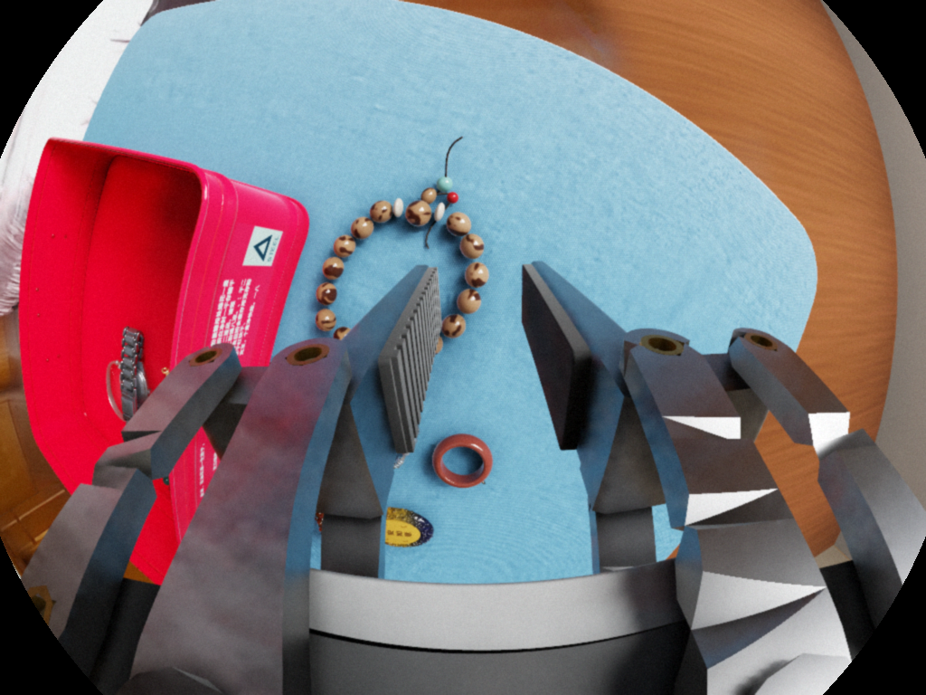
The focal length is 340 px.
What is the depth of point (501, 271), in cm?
14.5
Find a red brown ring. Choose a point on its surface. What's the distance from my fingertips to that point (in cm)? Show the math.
Where the fingertips would meet: pixel (480, 296), depth: about 11.0 cm
Red brown ring: pixel (462, 483), depth: about 15.5 cm
Ahead = object depth - fingertip depth = 15.5 - 11.0 = 4.5 cm
Right of the fingertips: about -0.6 cm
Down from the fingertips: about 8.1 cm
Straight-line distance = sqrt(ahead^2 + right^2 + down^2) = sqrt(4.5^2 + (-0.6)^2 + 8.1^2) = 9.3 cm
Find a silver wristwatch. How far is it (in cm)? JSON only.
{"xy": [132, 380], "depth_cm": 15.7}
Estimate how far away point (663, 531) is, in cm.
16.6
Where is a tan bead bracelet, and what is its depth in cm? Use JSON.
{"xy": [419, 214], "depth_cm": 13.1}
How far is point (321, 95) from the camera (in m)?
0.132
